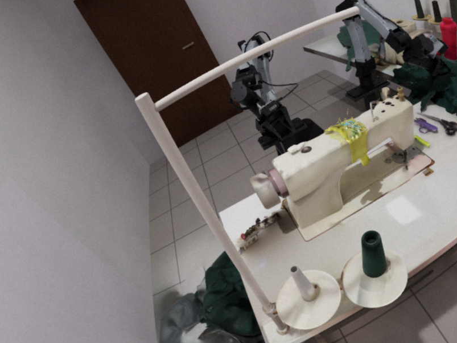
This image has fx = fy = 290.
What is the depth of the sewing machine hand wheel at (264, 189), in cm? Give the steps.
Actual span ≈ 9.4 cm
Edges: (256, 174), (273, 206)
Span in the image = √((273 − 256)² + (206 − 174)²) = 36 px
Depth = focal length × actual span / span in the image = 290 × 9.4 / 36 = 75.7 cm
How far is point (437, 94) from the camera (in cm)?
96.0
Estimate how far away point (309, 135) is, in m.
1.689
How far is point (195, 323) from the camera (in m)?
1.447
